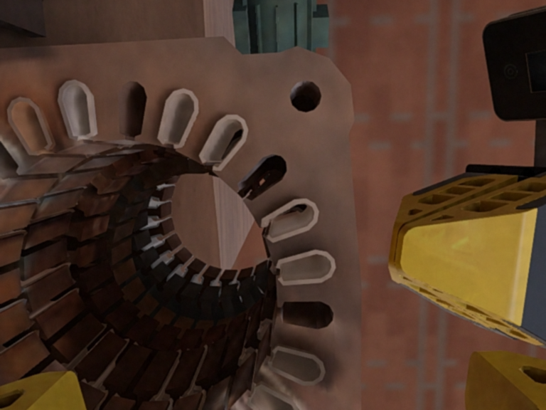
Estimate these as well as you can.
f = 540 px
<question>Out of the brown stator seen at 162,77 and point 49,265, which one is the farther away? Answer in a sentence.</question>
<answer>From the camera's viewpoint, the farther of the brown stator seen at 162,77 and point 49,265 is point 49,265.</answer>
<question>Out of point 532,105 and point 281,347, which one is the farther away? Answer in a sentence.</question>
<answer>From the camera's viewpoint, the farther of point 532,105 and point 281,347 is point 532,105.</answer>
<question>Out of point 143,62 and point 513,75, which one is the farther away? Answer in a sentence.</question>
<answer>From the camera's viewpoint, the farther of point 143,62 and point 513,75 is point 513,75.</answer>
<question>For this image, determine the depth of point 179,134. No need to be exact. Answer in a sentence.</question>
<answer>Measured from the camera, point 179,134 is 13 cm away.</answer>
